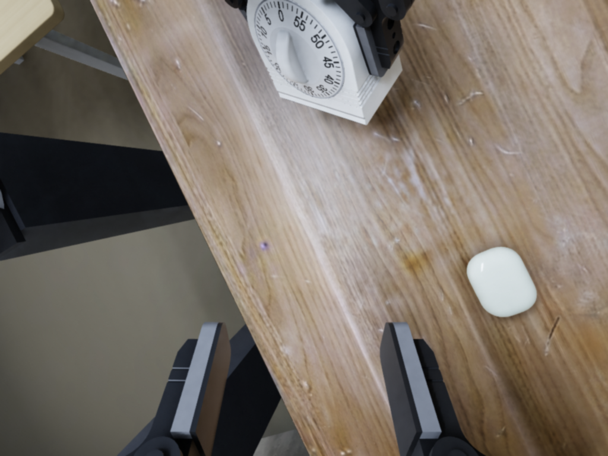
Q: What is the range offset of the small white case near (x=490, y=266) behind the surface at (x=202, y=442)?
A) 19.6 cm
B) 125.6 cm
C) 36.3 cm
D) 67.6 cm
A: A
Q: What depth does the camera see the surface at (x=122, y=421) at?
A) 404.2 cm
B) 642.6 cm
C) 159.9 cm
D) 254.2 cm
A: C
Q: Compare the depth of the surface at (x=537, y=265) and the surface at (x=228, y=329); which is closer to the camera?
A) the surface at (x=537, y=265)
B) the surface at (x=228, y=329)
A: A
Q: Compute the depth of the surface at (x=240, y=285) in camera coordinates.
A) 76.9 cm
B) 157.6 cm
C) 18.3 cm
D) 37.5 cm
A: D
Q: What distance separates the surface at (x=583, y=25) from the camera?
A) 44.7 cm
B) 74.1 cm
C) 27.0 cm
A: C
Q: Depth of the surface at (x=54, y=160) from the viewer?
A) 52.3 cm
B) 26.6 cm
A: A
